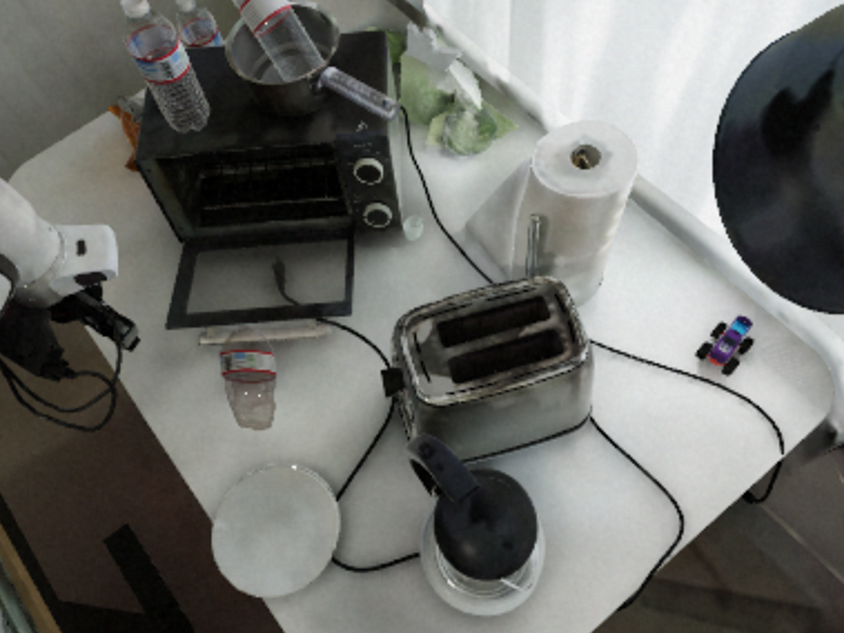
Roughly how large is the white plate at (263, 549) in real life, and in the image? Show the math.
Actual size ≈ 16.9 cm
Edge pixels: (275, 468), (275, 597)
Apparent size = 597 - 468 = 129 px
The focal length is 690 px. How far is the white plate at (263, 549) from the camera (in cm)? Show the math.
Distance from the camera = focal length * actual size / apparent size = 690 * 16.9 / 129 = 90.4 cm
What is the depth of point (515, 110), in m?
1.195
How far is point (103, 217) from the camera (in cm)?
118.8
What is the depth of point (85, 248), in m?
0.766
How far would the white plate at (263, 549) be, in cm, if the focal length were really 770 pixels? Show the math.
Distance from the camera = focal length * actual size / apparent size = 770 * 16.9 / 129 = 100.9 cm
